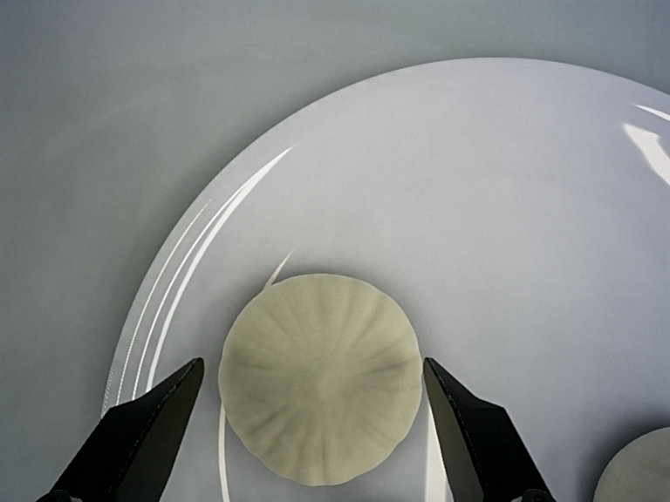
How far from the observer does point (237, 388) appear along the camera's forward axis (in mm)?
148

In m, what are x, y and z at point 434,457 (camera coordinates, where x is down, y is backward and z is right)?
(0.083, -0.177, 0.040)

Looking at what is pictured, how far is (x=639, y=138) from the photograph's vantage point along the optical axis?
193 millimetres

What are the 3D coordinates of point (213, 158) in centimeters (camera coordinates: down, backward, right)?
(-4.4, -21.0, -5.8)

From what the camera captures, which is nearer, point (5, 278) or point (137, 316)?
point (137, 316)

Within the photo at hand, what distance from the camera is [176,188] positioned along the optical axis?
20.7 cm

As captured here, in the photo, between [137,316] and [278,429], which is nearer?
[278,429]

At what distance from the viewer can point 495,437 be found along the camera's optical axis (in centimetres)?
10.0

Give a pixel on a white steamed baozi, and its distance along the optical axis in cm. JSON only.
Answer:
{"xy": [334, 359], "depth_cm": 13.6}

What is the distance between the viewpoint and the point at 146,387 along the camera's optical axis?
0.17 m

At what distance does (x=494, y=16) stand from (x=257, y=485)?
24.5 centimetres

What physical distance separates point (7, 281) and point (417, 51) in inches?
8.67

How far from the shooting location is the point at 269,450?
14.6cm

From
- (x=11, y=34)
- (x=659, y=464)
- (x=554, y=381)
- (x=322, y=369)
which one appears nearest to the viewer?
(x=322, y=369)

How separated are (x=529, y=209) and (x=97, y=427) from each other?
18.1cm

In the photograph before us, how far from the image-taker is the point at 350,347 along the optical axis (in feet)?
0.46

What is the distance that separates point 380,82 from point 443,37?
60mm

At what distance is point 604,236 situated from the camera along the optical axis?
19.6 cm
